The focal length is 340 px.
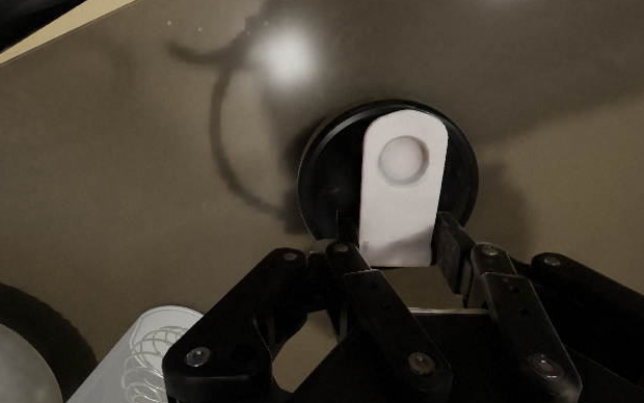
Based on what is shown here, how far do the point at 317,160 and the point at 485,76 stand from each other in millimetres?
106

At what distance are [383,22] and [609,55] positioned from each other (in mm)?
124

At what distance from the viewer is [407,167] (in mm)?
148

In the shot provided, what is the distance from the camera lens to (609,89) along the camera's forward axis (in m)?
0.192

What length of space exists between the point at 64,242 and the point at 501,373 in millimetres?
258

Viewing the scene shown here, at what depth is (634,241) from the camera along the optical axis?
0.226 metres

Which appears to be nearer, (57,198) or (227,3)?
(227,3)

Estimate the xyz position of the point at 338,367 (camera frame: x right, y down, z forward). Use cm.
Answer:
(0.4, 3.7, 7.6)

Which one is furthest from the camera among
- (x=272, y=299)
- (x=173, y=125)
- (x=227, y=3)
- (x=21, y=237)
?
(x=21, y=237)

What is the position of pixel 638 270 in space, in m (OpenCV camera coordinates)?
(0.215, 0.047, 0.234)

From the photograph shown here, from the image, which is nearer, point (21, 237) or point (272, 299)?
point (272, 299)

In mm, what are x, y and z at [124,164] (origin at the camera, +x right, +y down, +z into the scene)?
(-120, -22, 206)

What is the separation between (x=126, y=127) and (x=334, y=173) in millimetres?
128

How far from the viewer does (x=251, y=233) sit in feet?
0.730

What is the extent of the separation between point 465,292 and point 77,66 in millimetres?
224

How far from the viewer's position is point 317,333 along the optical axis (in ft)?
0.830

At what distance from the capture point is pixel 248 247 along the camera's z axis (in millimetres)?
226

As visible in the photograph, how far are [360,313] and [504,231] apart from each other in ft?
0.573

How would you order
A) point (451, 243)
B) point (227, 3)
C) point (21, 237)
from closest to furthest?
point (451, 243) → point (227, 3) → point (21, 237)

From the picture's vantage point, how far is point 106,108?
0.194m

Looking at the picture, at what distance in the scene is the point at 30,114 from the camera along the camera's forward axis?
0.195 m

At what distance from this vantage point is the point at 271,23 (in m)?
0.179

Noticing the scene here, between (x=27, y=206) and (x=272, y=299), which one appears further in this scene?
(x=27, y=206)
